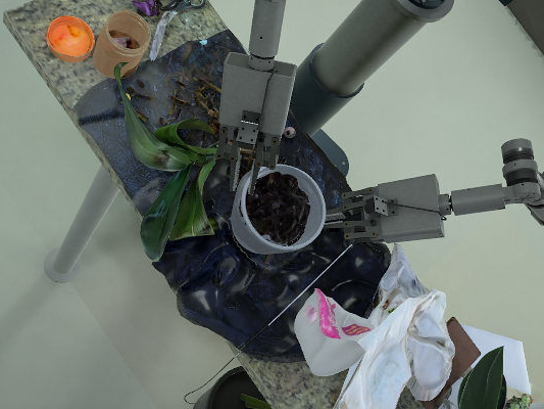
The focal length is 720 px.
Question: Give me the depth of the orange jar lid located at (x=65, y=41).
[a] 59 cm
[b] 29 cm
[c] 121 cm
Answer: [c]

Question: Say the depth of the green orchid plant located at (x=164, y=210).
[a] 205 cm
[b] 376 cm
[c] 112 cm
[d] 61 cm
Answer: [c]

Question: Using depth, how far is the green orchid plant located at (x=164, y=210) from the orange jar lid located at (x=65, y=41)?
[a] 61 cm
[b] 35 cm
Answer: [b]

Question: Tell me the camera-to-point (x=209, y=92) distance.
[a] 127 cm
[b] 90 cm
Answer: [a]

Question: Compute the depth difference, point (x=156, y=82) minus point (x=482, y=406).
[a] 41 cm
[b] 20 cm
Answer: [b]

